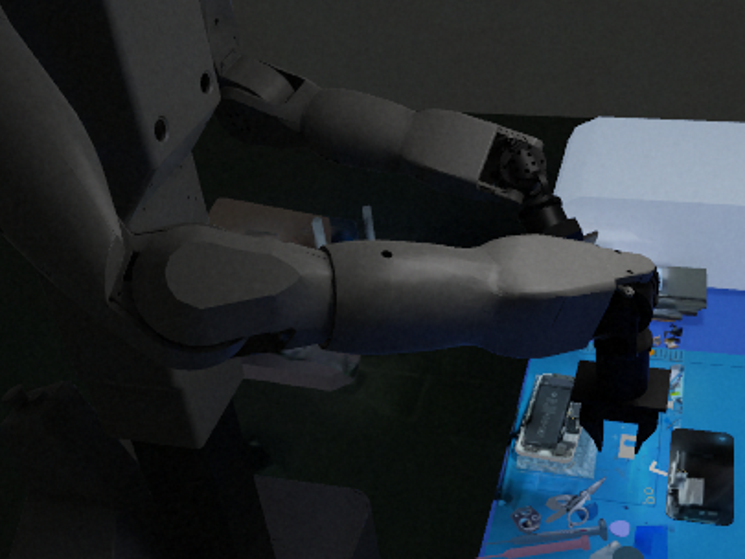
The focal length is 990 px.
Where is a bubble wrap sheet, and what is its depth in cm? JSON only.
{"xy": [587, 464], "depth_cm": 118.6}
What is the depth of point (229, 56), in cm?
142.5
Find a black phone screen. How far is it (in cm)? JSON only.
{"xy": [703, 471], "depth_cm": 116.2}
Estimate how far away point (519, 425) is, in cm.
125.0
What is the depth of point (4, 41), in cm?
82.2
